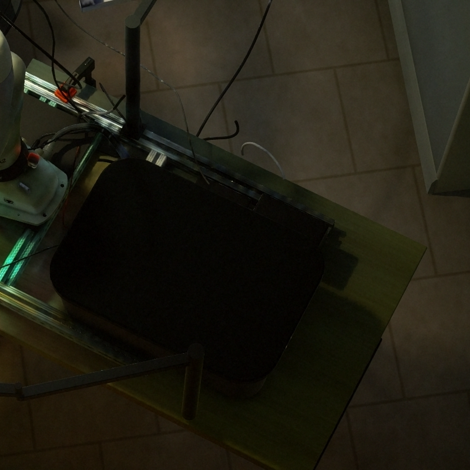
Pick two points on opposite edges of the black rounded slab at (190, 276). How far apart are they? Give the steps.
True span ≈ 51.8 cm
Endpoints: (74, 218), (295, 329)
Span in the image = √((295 - 74)² + (329 - 218)²) = 247 px
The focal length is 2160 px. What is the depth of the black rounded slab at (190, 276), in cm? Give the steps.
Distance from the camera = focal length × true span / span in the image = 2160 × 51.8 / 247 = 453.0 cm
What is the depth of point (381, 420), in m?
5.304
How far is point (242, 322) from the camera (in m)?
4.426
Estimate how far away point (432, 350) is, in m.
5.374
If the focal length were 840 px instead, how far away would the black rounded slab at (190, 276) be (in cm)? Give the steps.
Distance from the camera = focal length × true span / span in the image = 840 × 51.8 / 247 = 176.2 cm
